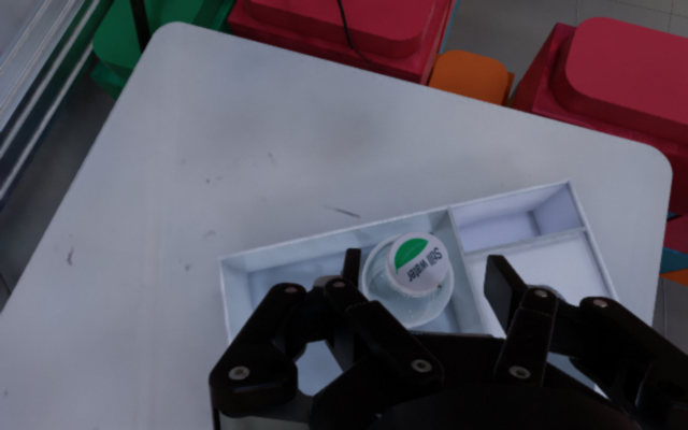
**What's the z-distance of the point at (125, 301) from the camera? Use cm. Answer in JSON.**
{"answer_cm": 40.7}

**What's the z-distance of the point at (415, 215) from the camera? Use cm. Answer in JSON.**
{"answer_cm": 33.6}

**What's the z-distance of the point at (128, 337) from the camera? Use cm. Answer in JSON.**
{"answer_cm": 39.7}

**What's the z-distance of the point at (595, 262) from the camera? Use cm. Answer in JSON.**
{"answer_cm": 32.2}

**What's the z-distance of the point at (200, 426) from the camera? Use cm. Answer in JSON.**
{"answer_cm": 37.2}

